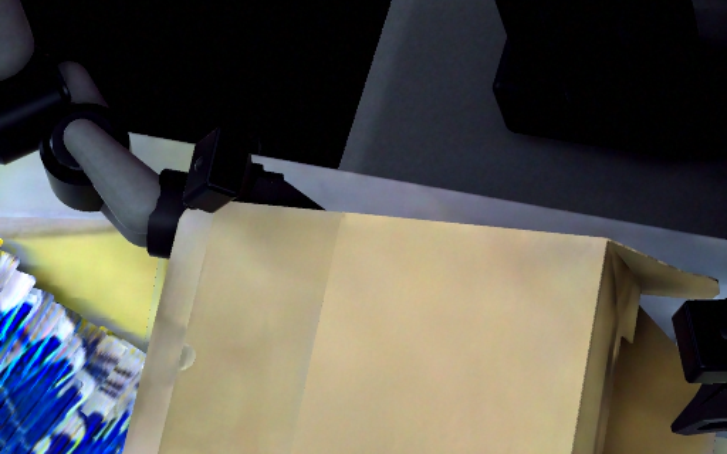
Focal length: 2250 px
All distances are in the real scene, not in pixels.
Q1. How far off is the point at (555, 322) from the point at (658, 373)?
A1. 0.10 m.

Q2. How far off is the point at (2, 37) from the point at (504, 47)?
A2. 0.71 m.

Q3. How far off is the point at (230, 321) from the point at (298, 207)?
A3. 0.09 m.

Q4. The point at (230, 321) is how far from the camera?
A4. 1.37 m.

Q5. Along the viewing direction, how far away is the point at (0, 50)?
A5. 1.43 m.

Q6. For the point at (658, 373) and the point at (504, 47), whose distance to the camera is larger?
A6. The point at (504, 47).

